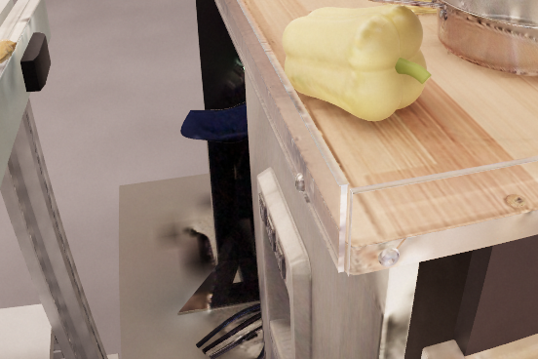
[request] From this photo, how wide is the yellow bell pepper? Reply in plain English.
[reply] To fit around the yellow bell pepper, the fingers should spread 6.2 cm.
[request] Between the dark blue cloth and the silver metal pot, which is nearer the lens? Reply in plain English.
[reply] Measured from the camera, the closer of the silver metal pot and the dark blue cloth is the silver metal pot.
